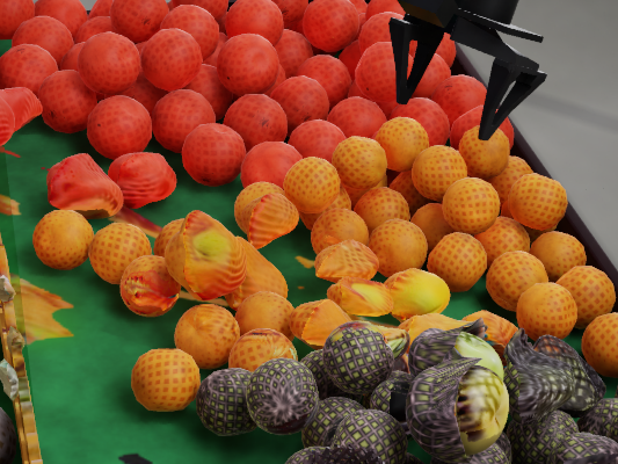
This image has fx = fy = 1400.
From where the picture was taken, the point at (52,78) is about 1.84m away.
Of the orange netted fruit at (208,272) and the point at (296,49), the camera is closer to the orange netted fruit at (208,272).
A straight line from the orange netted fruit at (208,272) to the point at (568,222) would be 0.49m long.
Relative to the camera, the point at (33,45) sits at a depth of 1.90m.
